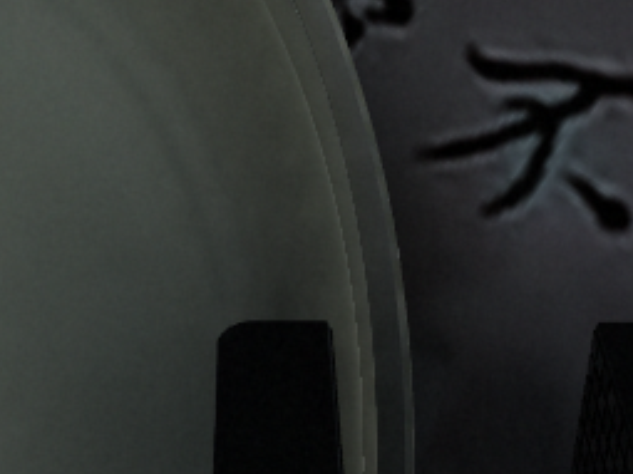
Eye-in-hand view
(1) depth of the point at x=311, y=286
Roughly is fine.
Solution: 6 in
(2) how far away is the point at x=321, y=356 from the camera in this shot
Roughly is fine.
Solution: 4 in
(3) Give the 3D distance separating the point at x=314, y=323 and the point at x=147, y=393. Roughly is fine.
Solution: 2 in
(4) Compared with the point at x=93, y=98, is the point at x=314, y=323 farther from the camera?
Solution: No
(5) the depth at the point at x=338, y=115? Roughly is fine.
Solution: 5 in
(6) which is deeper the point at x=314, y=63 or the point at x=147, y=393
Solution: The point at x=147, y=393
